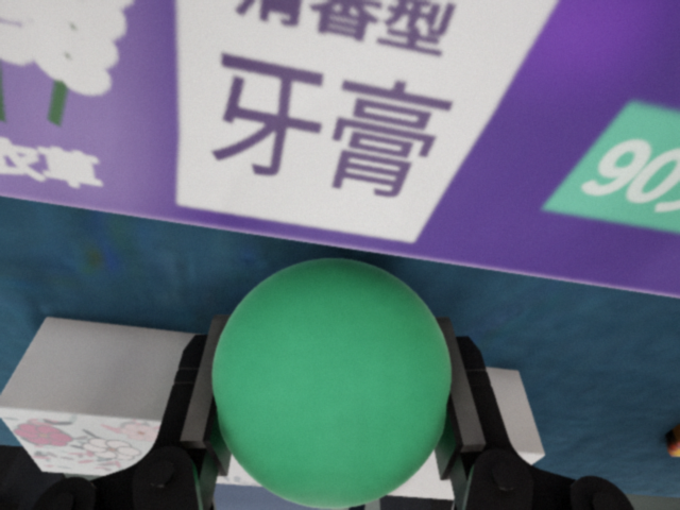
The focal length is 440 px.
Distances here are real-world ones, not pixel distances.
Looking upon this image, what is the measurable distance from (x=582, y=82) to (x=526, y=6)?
1.5cm

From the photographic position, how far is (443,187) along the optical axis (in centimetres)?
7.8

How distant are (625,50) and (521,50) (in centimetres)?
1.4

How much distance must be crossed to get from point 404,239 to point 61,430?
0.462ft

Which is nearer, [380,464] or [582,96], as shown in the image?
[582,96]

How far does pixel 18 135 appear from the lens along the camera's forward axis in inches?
2.78

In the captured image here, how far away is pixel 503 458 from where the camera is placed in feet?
0.305

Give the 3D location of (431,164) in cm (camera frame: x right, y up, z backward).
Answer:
(1.6, 1.5, -7.4)

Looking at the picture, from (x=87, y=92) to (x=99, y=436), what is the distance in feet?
0.435

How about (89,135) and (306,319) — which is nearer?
(89,135)

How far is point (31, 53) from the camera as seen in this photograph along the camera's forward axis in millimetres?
61

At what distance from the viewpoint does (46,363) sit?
0.151m

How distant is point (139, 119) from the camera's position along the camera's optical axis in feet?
0.225

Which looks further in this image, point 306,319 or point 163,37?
point 306,319

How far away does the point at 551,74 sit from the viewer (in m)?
0.063

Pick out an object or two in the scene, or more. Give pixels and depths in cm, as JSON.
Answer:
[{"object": "green ball", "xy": [353, 375], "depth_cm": 8.9}]

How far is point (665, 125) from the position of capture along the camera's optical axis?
0.069 m

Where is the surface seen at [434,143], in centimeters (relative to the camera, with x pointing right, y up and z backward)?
(1.5, 1.8, -7.1)
